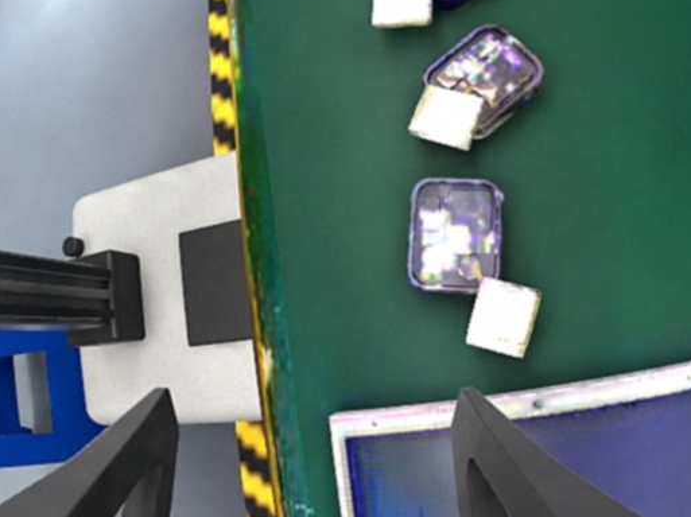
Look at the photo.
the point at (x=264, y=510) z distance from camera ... 100.2 cm.
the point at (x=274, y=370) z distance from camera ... 24.5 cm.
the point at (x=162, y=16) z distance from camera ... 122.7 cm.
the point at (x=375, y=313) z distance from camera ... 23.5 cm.
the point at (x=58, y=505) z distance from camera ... 5.8 cm.
